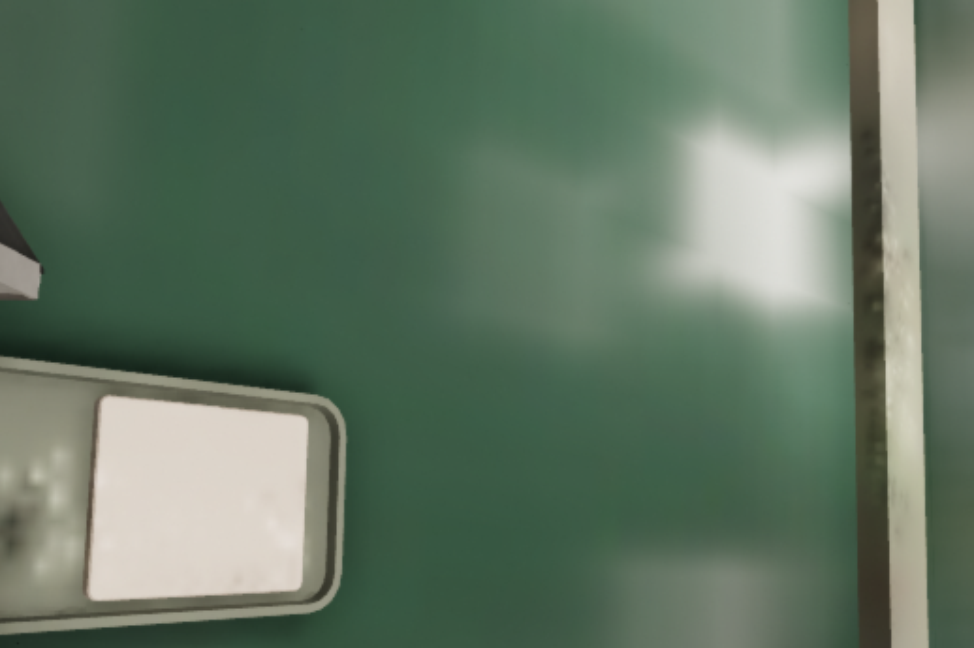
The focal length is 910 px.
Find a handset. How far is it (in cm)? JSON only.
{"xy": [217, 493], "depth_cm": 19.3}
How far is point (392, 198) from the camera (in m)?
0.25
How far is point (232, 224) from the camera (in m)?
0.22
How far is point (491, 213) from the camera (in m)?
0.27
